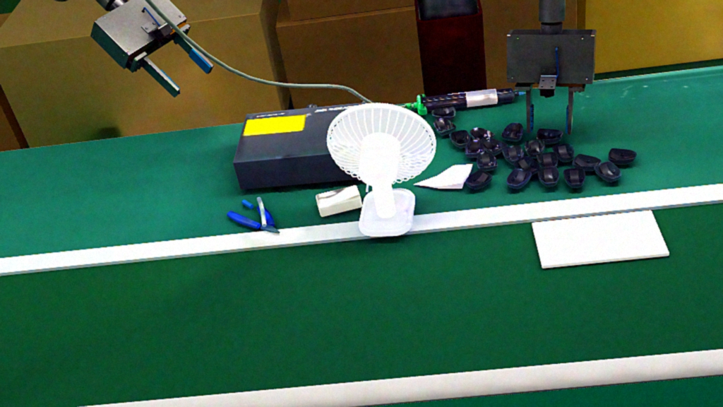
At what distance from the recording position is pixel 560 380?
1.10 meters

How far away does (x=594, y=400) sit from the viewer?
1068mm

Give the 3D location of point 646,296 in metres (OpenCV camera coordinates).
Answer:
(0.402, 0.131, 1.199)

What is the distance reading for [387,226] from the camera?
1370 millimetres

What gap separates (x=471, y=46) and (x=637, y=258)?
0.70m

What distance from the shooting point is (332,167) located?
1.49m

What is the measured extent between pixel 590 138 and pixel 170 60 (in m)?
1.84

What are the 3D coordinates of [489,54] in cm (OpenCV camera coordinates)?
(45.1, -52.5, 298.8)

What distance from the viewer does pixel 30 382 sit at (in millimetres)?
1238

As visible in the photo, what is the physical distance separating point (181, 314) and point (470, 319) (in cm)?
44.3

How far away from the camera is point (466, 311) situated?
122.5 centimetres

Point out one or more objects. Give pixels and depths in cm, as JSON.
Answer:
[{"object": "dark plastic shell", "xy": [544, 135], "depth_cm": 151.8}, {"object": "white desk fan", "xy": [389, 153], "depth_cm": 131.8}, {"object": "white sheet", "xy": [455, 174], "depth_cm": 144.8}, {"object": "black plastic shell", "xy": [578, 162], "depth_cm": 143.8}]

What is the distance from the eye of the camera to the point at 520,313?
120.8cm

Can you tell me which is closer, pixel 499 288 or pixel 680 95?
pixel 499 288

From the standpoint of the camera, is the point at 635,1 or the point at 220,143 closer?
the point at 220,143

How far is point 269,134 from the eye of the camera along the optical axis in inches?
60.71

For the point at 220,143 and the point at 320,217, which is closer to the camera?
the point at 320,217

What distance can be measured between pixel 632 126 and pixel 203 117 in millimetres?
1917
